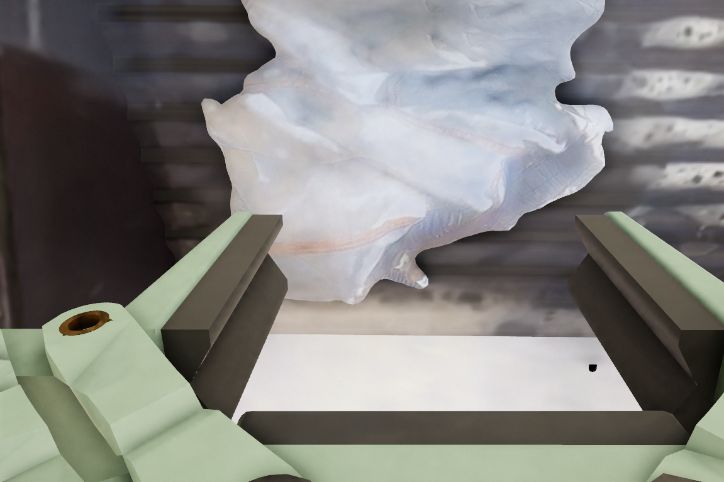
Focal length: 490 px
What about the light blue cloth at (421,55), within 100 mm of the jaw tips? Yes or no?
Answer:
Yes
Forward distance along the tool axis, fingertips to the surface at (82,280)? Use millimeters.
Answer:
42
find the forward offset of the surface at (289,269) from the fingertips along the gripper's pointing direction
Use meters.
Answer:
0.042
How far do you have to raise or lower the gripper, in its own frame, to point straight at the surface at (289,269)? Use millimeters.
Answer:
33 down
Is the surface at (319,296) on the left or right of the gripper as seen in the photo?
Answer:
left
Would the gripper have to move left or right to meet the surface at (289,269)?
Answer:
left
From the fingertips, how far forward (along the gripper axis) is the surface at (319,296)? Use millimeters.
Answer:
44
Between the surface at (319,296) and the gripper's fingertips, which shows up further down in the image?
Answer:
The surface at (319,296)
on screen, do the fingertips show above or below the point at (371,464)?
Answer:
Above
